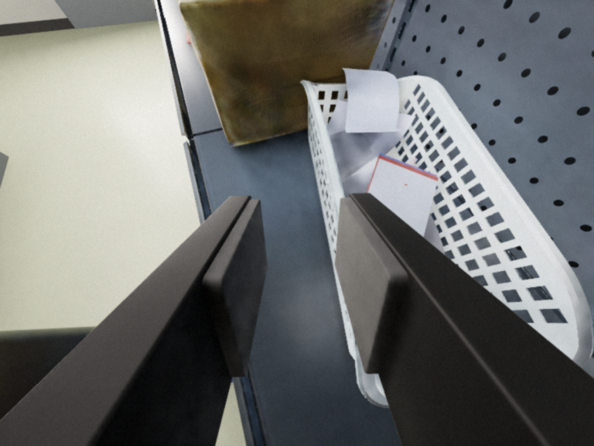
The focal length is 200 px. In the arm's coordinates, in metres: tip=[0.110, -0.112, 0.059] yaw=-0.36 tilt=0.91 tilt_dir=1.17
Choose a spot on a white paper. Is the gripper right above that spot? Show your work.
White paper: at (364, 86)
Spot straight below the gripper: (292, 285)
Gap right in the picture ≈ 0.074 m
Gap up in the picture ≈ 0.187 m
Picture right, in the arm's axes = (cos(yaw), sin(yaw)) = (cos(-0.36), sin(-0.36)) = (0.936, -0.352)
Picture up, in the arm's axes = (-sin(yaw), cos(yaw)) = (0.352, 0.936)
Move = gap right * picture right + gap up * picture up = 0.074 * (0.936, -0.352) + 0.187 * (0.352, 0.936) = (0.135, 0.149) m
Goal = tip + move = (0.110, -0.112) + (0.135, 0.149) = (0.245, 0.037) m
Length of the move = sqrt(0.135^2 + 0.149^2) = 0.201 m
Lined up (within 0.02 m)? 0.201 >= 0.02, so no
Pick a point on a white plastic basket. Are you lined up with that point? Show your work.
White plastic basket: at (495, 188)
Spot straight below the gripper: (292, 285)
Gap right in the picture ≈ 0.137 m
Gap up in the picture ≈ 0.051 m
Picture right, in the arm's axes = (cos(yaw), sin(yaw)) = (cos(-0.36), sin(-0.36)) = (0.936, -0.352)
Picture up, in the arm's axes = (-sin(yaw), cos(yaw)) = (0.352, 0.936)
Move = gap right * picture right + gap up * picture up = 0.137 * (0.936, -0.352) + 0.051 * (0.352, 0.936) = (0.146, 0.000) m
Goal = tip + move = (0.110, -0.112) + (0.146, 0.000) = (0.256, -0.112) m
Length of the move = sqrt(0.146^2 + 0.000^2) = 0.146 m
Lined up (within 0.02 m)? 0.146 >= 0.02, so no
